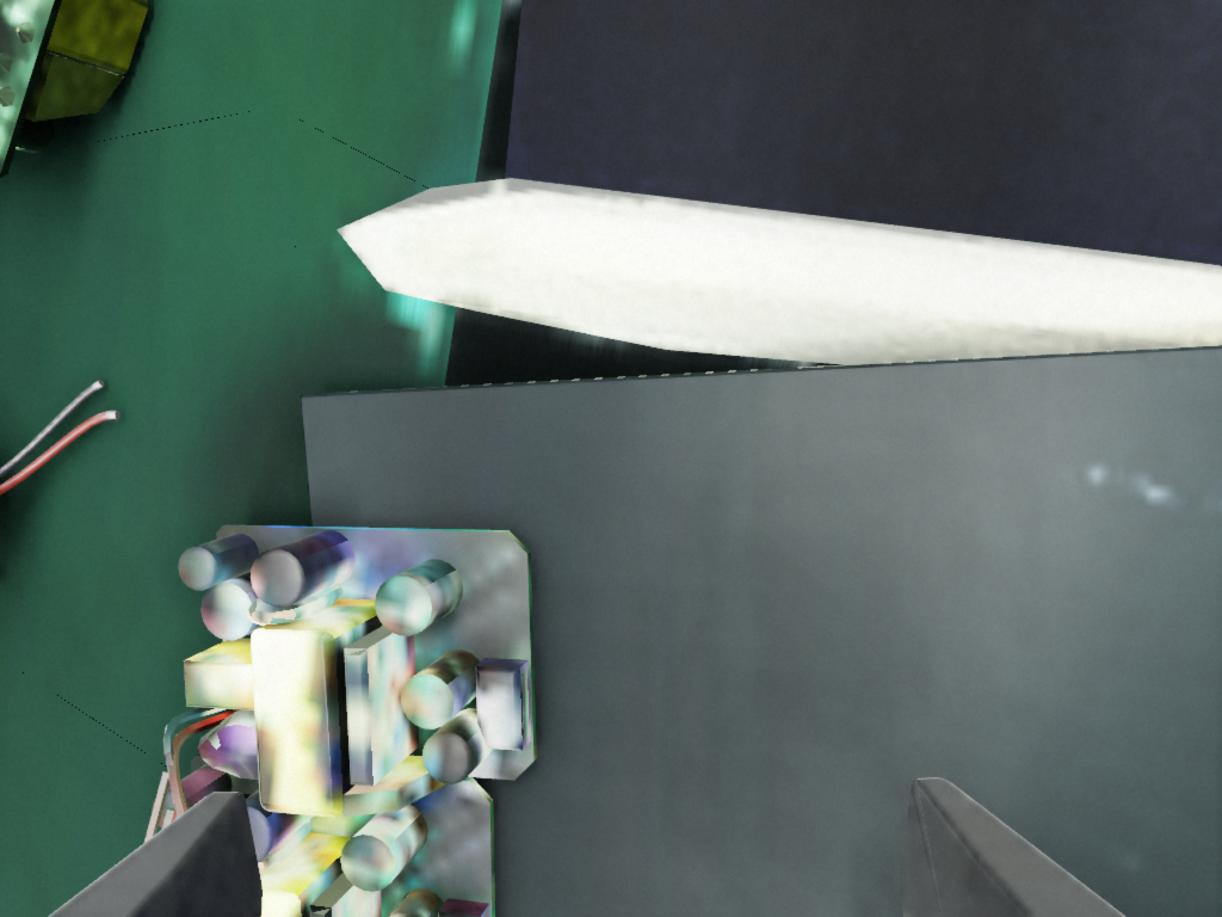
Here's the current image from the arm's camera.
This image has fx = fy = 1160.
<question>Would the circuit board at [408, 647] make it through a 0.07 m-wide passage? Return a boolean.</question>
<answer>true</answer>
